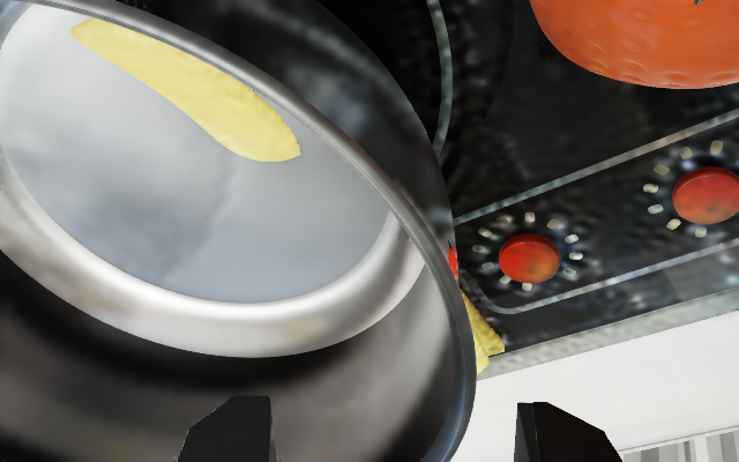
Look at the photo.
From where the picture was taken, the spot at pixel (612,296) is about 178 mm away.
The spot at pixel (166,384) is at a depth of 189 mm.
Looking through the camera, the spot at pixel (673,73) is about 100 mm away.
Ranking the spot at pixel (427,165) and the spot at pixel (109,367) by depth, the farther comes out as the spot at pixel (109,367).
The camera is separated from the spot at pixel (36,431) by 175 mm.
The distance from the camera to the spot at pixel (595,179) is 159 mm.
